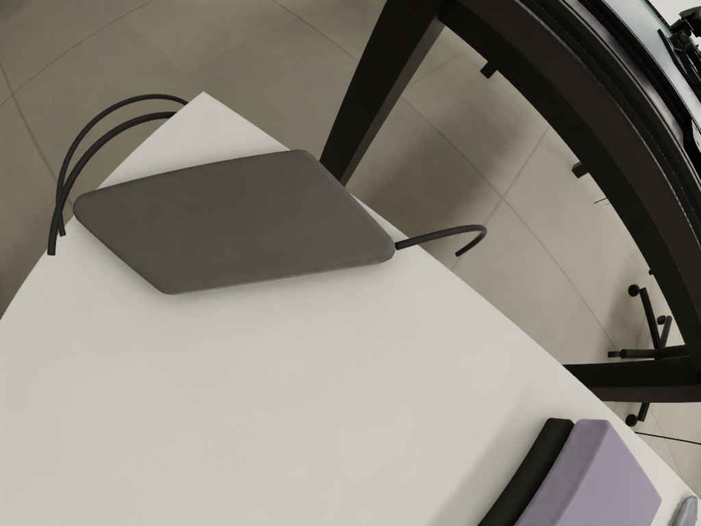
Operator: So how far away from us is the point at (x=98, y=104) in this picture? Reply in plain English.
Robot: Maybe 76 centimeters.
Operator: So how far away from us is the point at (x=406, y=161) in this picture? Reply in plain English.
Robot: Maybe 99 centimeters.
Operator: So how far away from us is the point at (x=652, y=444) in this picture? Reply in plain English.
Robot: Maybe 108 centimeters.
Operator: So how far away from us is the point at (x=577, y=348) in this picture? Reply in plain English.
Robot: Maybe 102 centimeters.
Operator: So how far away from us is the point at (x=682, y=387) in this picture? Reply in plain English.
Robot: Maybe 29 centimeters.
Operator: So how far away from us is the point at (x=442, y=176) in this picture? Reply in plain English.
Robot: Maybe 101 centimeters.
